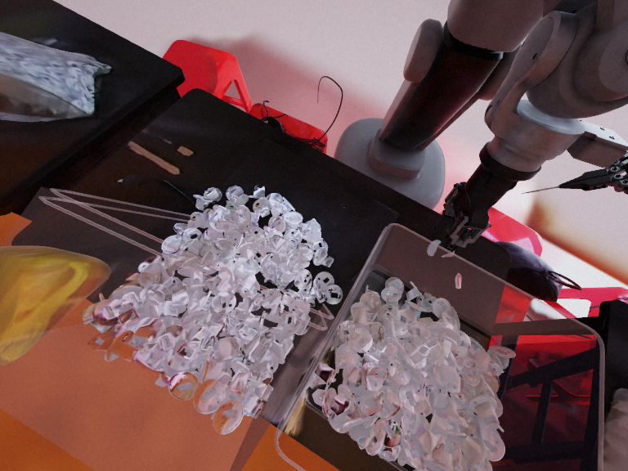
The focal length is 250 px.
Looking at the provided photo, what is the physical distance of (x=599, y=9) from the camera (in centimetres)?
19.5

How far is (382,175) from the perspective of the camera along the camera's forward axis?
1138mm

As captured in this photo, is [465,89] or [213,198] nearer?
[213,198]

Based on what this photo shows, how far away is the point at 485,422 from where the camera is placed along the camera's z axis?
316 millimetres

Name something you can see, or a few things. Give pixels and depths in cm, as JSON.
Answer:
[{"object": "white cap", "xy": [504, 356], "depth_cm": 38.2}]

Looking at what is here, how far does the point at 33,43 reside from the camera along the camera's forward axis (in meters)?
0.558

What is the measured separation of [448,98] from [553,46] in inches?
23.14

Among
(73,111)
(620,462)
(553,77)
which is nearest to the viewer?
(553,77)

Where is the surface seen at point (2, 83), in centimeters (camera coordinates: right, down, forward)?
(-53.4, -26.1, 42.7)

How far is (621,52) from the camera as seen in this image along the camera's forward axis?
19.3 centimetres

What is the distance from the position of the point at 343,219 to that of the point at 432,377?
288mm

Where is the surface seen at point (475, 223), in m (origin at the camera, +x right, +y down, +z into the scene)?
(0.227, -0.017, 0.350)

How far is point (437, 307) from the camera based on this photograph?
406 mm

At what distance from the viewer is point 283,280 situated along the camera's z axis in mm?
395

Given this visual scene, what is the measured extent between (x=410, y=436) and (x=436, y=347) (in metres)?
0.112

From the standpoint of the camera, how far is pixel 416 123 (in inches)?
33.85

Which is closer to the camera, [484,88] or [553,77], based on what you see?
[553,77]

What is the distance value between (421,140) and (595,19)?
82.2cm
